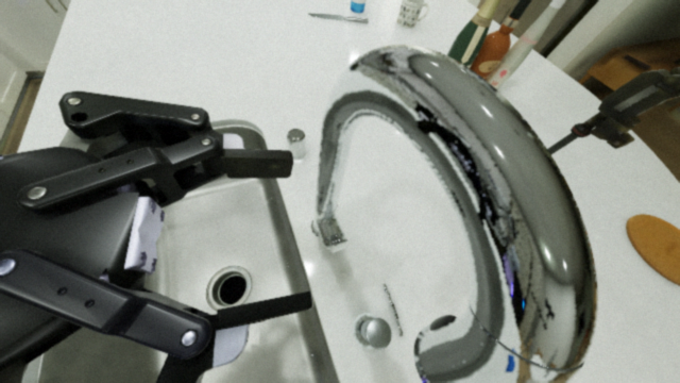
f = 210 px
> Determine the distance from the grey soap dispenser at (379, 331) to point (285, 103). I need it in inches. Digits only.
23.8
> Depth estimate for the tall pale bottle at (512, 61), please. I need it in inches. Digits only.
26.9
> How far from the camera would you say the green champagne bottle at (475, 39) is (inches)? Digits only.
24.8
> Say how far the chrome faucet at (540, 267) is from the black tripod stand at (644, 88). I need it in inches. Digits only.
20.0
